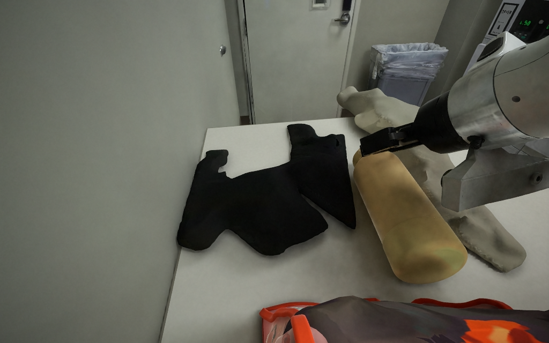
- Work out how far the yellow water bottle at 413,229 is from the camera's viewpoint. (Unit: millimetres) Number only.
= 303
- How wide is the yellow water bottle at 413,229 from the gripper's point of view in millimetres? Number only.
= 91
